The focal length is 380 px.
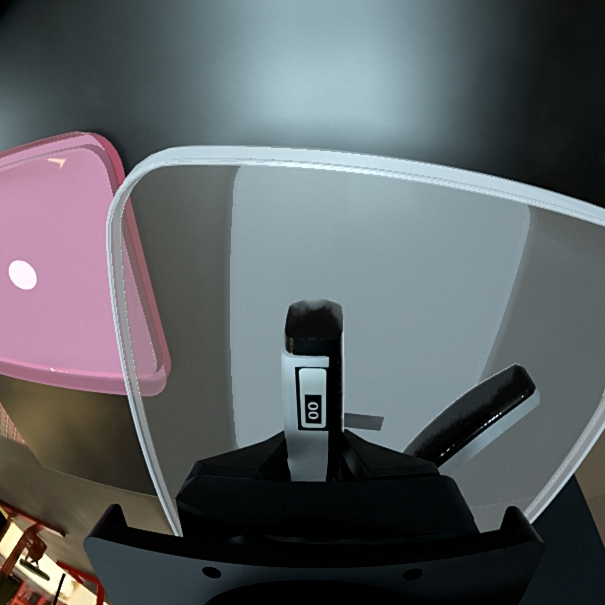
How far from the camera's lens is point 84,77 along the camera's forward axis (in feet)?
0.57

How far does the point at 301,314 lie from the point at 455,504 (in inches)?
2.90

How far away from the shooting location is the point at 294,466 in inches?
5.74

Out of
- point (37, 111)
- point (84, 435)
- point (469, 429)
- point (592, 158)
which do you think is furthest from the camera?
point (84, 435)

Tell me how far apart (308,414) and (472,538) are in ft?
0.24

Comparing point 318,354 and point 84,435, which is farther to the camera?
point 84,435

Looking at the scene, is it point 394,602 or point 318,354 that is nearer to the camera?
point 394,602

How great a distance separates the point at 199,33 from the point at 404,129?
119 mm

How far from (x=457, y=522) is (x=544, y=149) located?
0.611 ft

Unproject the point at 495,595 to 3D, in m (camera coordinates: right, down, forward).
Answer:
(0.043, 0.070, 0.063)

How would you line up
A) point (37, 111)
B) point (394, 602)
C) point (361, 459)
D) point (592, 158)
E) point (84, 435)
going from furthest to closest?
point (84, 435)
point (37, 111)
point (592, 158)
point (361, 459)
point (394, 602)

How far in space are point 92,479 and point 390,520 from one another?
0.44 metres

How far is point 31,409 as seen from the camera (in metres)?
0.34

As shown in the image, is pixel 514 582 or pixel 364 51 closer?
pixel 514 582

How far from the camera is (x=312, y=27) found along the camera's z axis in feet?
0.50

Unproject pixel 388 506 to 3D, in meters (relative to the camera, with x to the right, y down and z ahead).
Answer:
(0.019, 0.048, 0.079)

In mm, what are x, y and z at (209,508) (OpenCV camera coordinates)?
(-22, 49, 80)

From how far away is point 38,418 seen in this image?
0.34 meters

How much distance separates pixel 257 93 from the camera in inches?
6.80

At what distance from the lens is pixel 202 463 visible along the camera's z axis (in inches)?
3.73

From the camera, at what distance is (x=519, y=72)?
147 mm

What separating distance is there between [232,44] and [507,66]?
14.2 centimetres

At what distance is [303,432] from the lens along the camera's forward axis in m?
0.13
